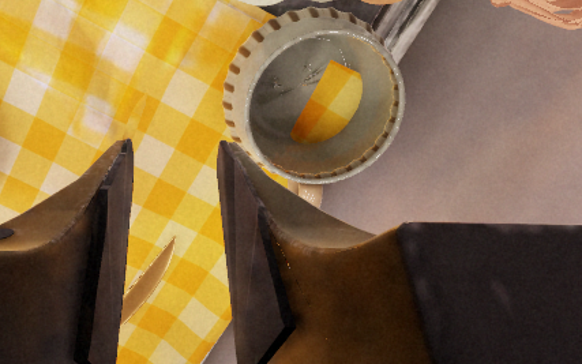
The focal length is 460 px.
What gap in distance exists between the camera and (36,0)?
0.262 metres

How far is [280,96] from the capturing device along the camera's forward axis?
1.054 ft

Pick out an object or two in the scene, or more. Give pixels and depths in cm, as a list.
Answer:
- cup (304,47): 31.2 cm

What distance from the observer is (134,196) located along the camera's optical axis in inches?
12.96

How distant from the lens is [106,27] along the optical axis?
0.279 meters

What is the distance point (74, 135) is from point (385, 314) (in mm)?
310

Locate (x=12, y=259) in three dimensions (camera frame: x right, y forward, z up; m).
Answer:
(-0.033, 0.048, -0.009)

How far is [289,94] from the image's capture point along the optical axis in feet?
1.058

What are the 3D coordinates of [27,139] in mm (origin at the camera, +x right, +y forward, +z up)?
(-194, 296, 31)

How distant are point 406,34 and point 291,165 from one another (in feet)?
0.457

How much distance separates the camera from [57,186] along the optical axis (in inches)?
12.38

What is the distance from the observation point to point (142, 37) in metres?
0.287

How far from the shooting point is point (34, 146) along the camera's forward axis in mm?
299
